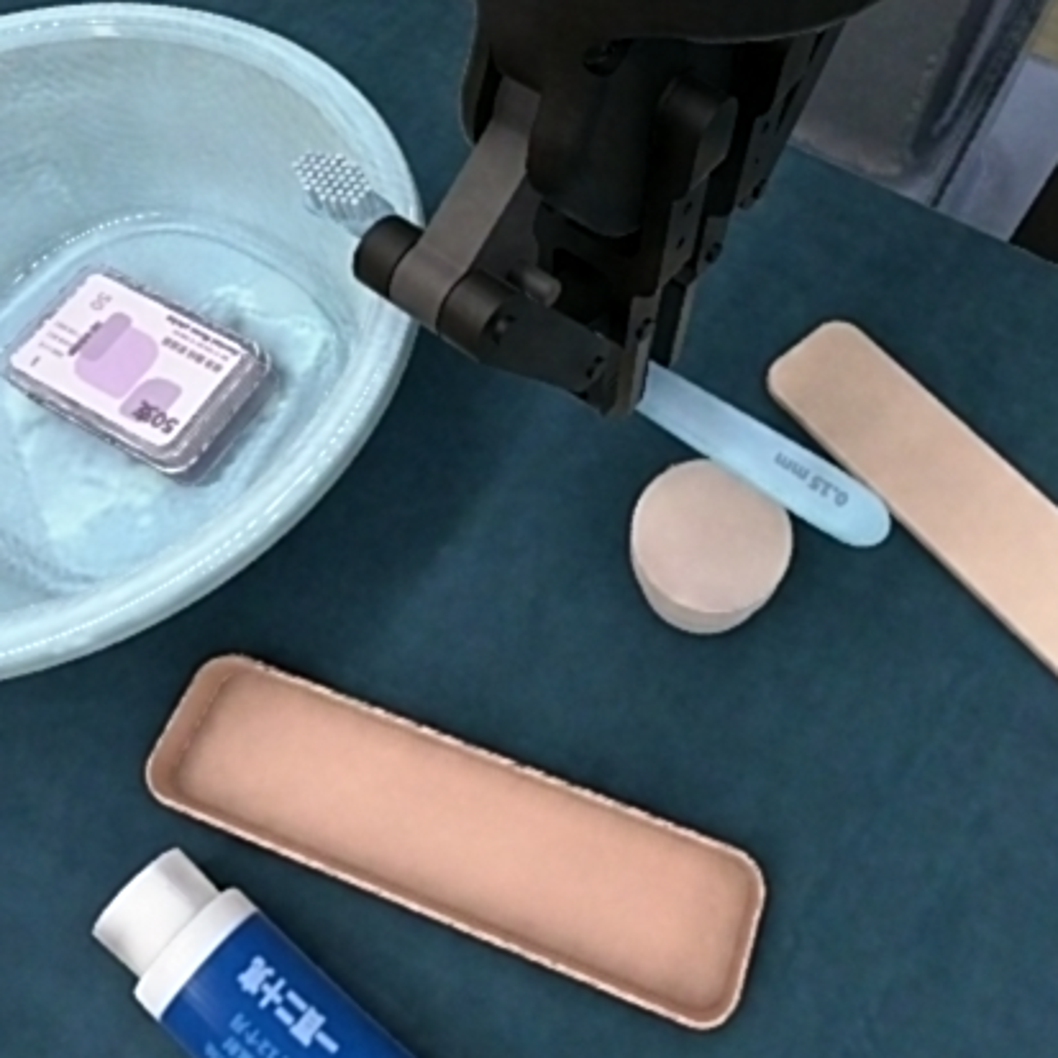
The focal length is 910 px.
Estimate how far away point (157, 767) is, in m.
0.30
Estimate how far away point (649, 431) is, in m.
0.38
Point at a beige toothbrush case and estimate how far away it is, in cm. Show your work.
Location: (505, 818)
Edges: (174, 710), (750, 953)
Size in the image = √((750 - 174)² + (953 - 710)²) = 625 px
True size ≈ 20.8 cm
Distance from the camera = focal length × true size / size in the image = 910 × 20.8 / 625 = 30.3 cm
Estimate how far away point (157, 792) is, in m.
0.29
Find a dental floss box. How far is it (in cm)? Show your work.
Location: (80, 357)
Edges: (38, 311), (245, 428)
Size in the image = √((245 - 38)² + (428 - 311)²) = 238 px
True size ≈ 9.9 cm
Distance from the camera = focal length × true size / size in the image = 910 × 9.9 / 238 = 37.9 cm
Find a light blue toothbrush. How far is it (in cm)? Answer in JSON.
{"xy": [810, 475], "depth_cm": 22.2}
